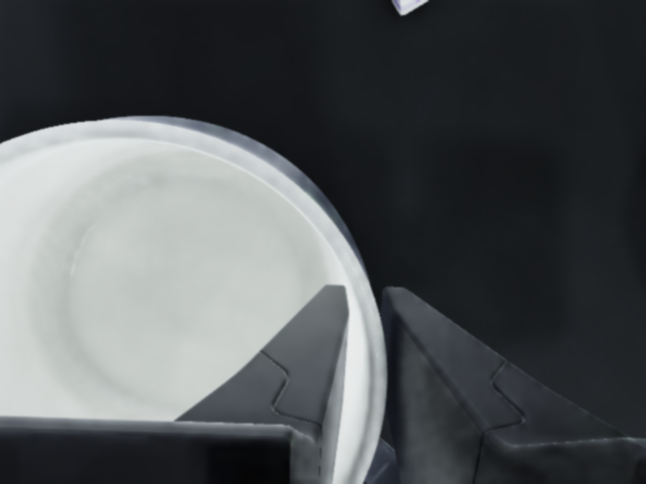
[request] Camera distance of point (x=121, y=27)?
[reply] Close to 0.216 m.
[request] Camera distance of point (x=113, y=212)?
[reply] Close to 0.162 m.
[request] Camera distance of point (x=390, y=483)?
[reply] Close to 0.154 m.
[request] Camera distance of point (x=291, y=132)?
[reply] Close to 0.204 m.
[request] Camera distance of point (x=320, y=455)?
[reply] Close to 0.061 m.
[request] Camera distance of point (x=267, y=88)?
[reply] Close to 0.206 m.
